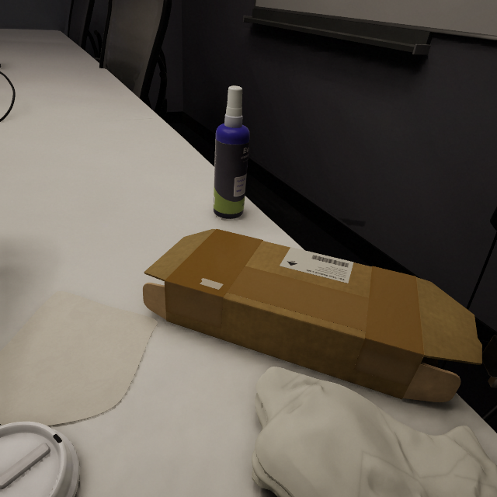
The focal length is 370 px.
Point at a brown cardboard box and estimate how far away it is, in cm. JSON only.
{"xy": [390, 316], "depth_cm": 34.4}
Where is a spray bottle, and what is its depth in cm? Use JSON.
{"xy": [226, 197], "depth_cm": 56.8}
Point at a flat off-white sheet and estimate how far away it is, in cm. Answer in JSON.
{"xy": [64, 338], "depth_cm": 36.4}
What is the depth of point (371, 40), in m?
1.421
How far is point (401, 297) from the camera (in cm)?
37.2
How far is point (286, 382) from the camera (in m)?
0.309
